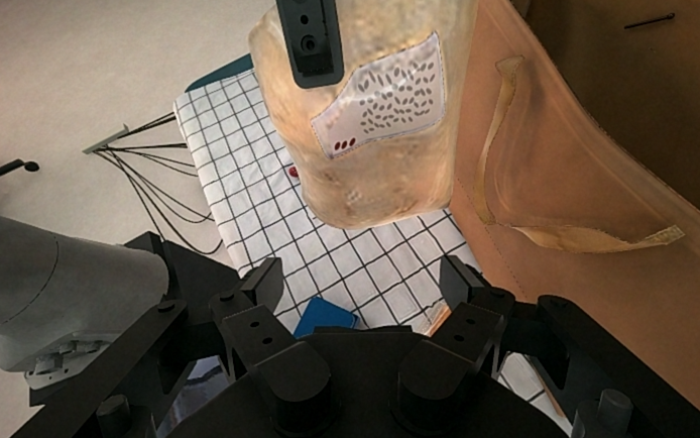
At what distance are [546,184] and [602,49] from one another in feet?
0.546

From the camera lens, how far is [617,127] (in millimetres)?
259

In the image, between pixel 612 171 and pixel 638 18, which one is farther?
pixel 638 18

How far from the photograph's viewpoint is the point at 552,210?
8.23 inches

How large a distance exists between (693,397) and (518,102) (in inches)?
8.99

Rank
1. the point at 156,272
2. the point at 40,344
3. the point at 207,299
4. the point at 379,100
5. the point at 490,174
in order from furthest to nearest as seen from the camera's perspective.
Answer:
1. the point at 207,299
2. the point at 156,272
3. the point at 40,344
4. the point at 490,174
5. the point at 379,100

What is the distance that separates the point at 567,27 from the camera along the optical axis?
10.61 inches

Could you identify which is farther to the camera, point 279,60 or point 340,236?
point 340,236

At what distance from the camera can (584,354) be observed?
0.071 m

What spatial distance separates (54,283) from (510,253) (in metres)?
0.499

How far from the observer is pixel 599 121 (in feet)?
0.898

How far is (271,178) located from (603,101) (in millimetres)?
471

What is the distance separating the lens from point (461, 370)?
0.186 feet

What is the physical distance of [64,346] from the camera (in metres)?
0.343

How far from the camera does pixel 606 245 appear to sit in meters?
0.158

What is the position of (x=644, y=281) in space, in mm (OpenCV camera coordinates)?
(183, 38, 162)

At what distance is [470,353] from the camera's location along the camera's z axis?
6.5 centimetres

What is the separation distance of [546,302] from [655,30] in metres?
0.280

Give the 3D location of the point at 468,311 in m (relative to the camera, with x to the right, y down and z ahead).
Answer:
(0.036, 0.028, 0.081)

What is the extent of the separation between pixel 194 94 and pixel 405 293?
63.7 cm

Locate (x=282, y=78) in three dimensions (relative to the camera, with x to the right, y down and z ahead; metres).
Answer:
(-0.031, -0.065, 0.125)

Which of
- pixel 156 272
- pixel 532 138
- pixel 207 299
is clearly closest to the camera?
pixel 532 138

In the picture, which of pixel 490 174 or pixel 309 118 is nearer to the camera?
pixel 309 118
